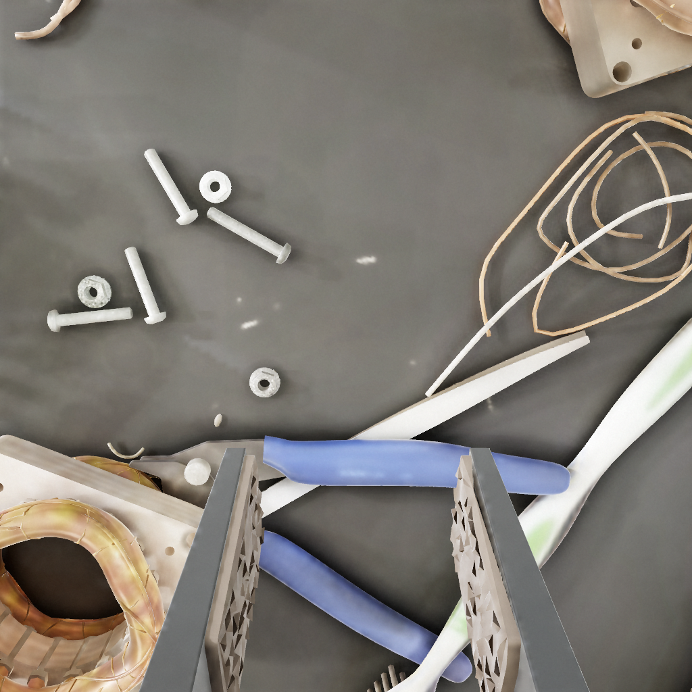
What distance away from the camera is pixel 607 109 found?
197mm

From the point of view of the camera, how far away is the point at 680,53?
0.546 feet

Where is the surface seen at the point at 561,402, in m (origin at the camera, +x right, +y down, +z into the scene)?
(0.071, 0.019, 0.212)

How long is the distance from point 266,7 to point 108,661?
0.19 meters

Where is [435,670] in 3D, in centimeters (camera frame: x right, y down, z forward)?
(2.9, 10.4, 20.6)

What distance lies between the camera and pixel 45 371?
195mm

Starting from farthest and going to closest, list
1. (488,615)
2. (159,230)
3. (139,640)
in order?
1. (159,230)
2. (139,640)
3. (488,615)

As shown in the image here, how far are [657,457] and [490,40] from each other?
146 millimetres

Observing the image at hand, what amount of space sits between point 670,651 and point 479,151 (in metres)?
0.19

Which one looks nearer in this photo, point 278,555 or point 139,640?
point 139,640

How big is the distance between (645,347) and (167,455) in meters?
0.16

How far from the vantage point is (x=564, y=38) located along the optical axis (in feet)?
0.62

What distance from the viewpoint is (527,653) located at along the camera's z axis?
0.09 metres

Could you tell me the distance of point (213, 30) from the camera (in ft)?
0.60

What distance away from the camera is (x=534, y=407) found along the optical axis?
0.21m

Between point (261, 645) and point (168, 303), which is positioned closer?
point (168, 303)

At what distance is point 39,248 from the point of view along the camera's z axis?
0.19m
